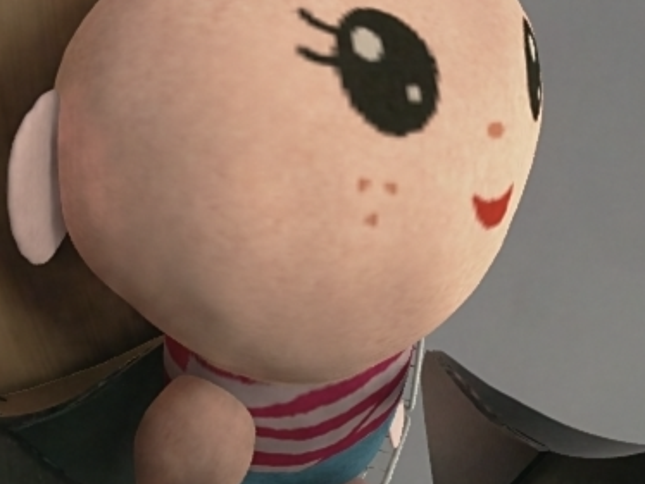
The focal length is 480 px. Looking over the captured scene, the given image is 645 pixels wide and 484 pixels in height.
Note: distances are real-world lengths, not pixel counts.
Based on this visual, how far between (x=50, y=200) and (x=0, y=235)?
0.035 metres

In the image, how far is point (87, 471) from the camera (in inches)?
3.33

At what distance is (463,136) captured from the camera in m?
0.071

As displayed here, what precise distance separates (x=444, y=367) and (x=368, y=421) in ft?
0.085

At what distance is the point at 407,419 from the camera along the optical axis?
260 millimetres

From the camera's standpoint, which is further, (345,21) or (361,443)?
(361,443)

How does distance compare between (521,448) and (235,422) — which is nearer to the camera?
(521,448)

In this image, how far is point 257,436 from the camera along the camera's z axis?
0.359ft

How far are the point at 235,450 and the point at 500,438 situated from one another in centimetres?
5.7

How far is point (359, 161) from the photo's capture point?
62 mm

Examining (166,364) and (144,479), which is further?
(166,364)

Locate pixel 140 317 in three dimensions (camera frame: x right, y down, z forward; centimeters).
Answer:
(-5.5, 2.2, 13.5)

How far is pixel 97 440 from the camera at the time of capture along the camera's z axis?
0.298 feet

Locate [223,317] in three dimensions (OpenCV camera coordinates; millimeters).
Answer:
(-15, 11, 69)

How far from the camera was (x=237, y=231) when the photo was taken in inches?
2.37

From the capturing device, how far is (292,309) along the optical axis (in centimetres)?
6.8
